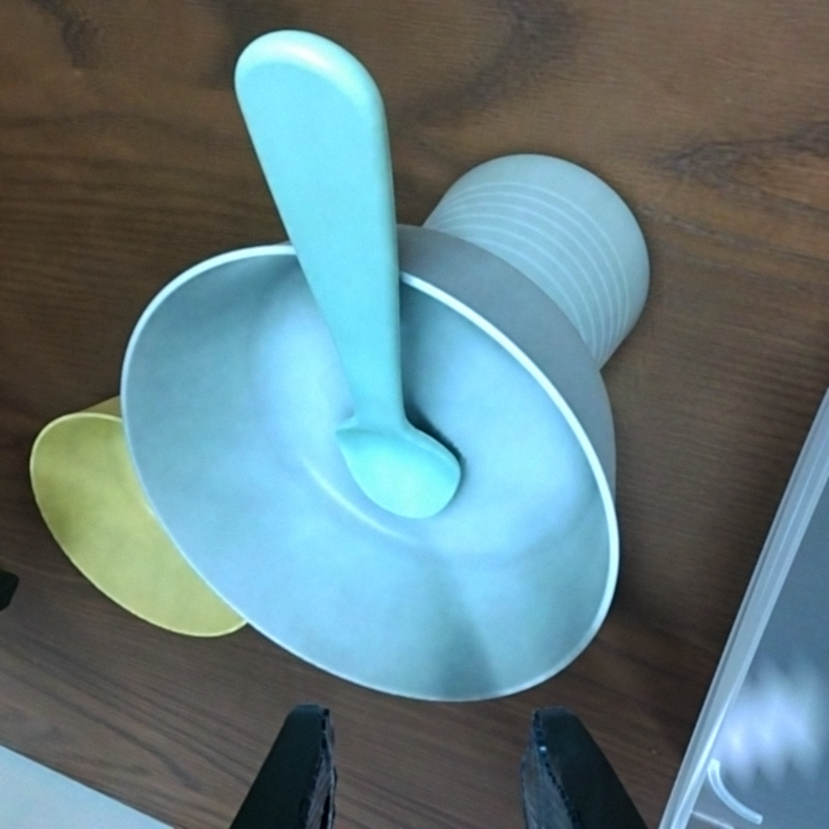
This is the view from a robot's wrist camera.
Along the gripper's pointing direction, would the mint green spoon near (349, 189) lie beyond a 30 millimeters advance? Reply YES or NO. YES
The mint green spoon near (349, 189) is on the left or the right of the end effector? left
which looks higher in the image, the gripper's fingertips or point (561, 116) point (561, 116)
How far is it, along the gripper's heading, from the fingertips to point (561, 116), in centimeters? 18.8 centimeters
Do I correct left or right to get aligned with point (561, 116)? right
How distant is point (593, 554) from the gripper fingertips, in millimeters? 80 millimeters
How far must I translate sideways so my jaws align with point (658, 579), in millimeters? right 92 millimeters
